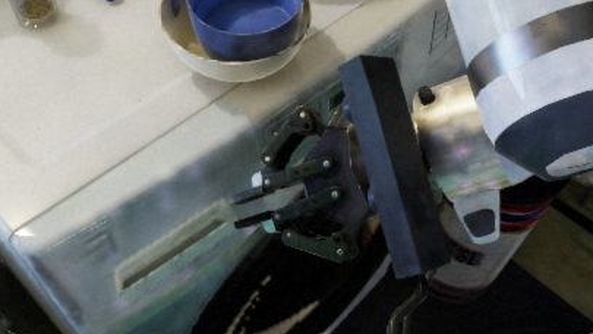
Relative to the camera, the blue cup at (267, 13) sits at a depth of 0.606 metres.
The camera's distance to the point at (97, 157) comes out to 0.526 metres.
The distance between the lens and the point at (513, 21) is 0.313 metres.
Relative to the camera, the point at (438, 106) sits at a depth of 0.422 metres.
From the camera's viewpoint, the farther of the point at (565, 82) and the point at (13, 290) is the point at (13, 290).
